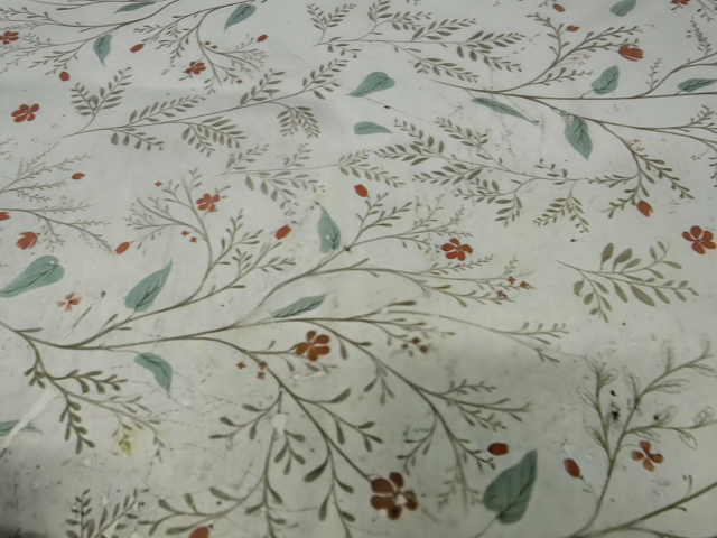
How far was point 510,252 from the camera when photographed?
0.981 feet

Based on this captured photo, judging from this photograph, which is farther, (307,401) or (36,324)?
(36,324)

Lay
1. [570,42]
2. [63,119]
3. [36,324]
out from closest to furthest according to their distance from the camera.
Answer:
[36,324] → [63,119] → [570,42]

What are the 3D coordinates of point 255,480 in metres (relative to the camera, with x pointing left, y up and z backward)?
(0.043, -0.089, -0.241)

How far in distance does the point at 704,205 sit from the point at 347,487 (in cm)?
24.3

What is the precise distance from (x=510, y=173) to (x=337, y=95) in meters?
0.120

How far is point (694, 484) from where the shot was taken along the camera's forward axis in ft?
0.779

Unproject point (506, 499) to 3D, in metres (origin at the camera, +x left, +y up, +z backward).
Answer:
(-0.061, -0.095, -0.236)

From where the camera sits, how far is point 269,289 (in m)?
0.289

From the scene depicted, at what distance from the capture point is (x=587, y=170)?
327 mm

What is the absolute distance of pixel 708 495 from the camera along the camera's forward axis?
23.5 centimetres

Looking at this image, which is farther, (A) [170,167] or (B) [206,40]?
(B) [206,40]

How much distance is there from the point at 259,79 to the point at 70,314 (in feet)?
0.617

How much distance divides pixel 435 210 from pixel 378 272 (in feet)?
0.169

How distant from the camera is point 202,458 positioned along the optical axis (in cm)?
24.6

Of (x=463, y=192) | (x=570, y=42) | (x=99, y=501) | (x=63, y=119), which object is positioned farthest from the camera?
(x=570, y=42)

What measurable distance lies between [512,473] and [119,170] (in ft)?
0.872

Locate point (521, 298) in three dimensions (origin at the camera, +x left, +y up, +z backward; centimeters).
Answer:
(-8.1, -1.5, -28.5)

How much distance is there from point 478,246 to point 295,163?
0.117 metres

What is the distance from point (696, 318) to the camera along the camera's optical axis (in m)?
0.277

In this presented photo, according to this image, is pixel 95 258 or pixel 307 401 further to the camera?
pixel 95 258

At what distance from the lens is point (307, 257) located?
0.982 ft

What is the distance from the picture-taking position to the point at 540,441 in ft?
0.813
